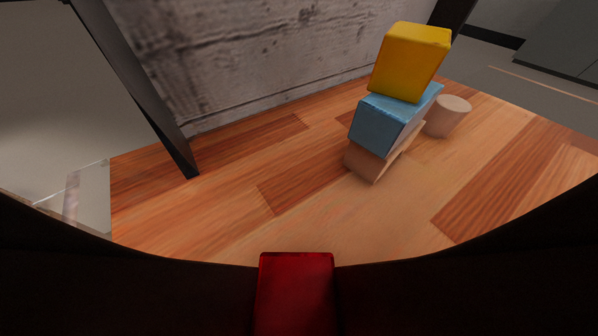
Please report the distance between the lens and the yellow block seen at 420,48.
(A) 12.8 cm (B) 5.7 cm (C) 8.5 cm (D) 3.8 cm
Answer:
C
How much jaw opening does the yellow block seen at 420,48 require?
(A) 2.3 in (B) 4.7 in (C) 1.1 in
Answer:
C
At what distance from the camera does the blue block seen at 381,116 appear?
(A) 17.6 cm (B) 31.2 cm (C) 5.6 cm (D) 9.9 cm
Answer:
D
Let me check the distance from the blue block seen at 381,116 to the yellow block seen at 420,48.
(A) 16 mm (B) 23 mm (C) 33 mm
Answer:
C
